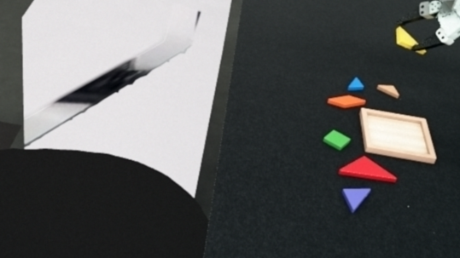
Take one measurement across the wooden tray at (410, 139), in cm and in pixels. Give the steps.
True span ~ 12.6 cm
Edges: (361, 129), (431, 141)
Apparent span = sqrt((431 - 361)**2 + (141 - 129)**2) = 71 px
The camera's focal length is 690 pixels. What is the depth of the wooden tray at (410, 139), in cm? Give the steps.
Distance = focal length * true span / apparent span = 690 * 12.6 / 71 = 122.5 cm
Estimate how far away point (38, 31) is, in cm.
171.8
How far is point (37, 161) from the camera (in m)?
1.424
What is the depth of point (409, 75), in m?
1.454
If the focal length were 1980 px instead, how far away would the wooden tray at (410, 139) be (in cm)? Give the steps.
Distance = focal length * true span / apparent span = 1980 * 12.6 / 71 = 351.4 cm
